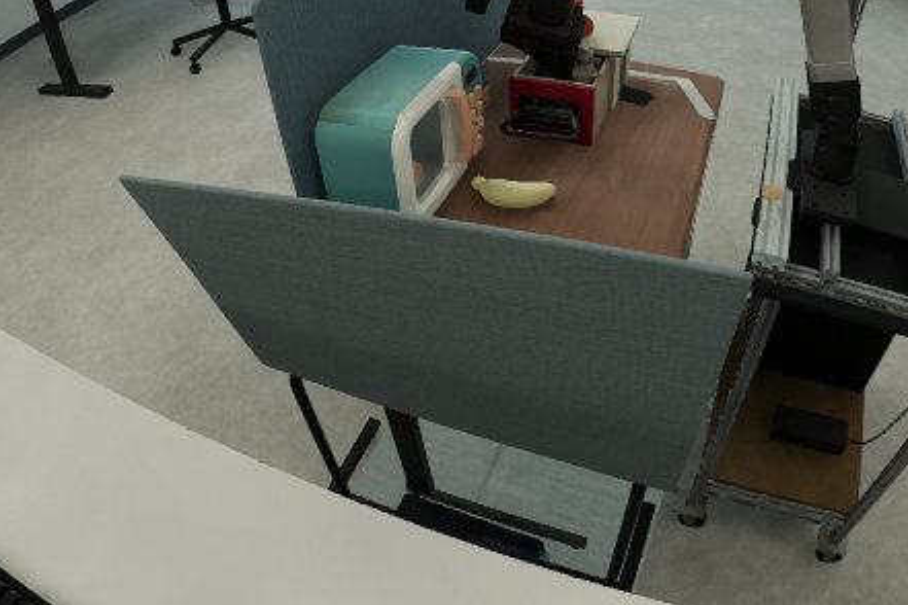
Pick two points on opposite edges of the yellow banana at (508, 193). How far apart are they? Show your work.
True size ≈ 8.0 cm
Edge pixels: (479, 191), (549, 197)
Size in the image = sqrt((549 - 479)^2 + (197 - 191)^2) = 70 px
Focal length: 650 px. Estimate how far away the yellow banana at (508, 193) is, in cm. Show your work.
Depth = focal length * true size / size in the image = 650 * 8.0 / 70 = 74.3 cm
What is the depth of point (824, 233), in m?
0.709
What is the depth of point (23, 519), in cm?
39.8
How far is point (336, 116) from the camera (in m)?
0.626
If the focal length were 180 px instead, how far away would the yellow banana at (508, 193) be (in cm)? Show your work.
Depth = focal length * true size / size in the image = 180 * 8.0 / 70 = 20.6 cm
